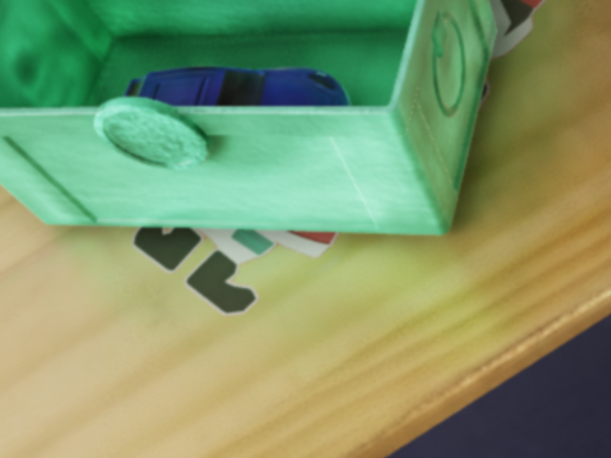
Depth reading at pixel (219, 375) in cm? 42.0
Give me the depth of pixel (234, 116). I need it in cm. 38.6
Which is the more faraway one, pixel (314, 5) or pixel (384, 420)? pixel (314, 5)
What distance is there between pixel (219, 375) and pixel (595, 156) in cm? 11.5
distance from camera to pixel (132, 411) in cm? 42.3
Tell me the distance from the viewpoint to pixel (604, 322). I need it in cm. 99.2
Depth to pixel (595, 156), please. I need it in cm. 41.4
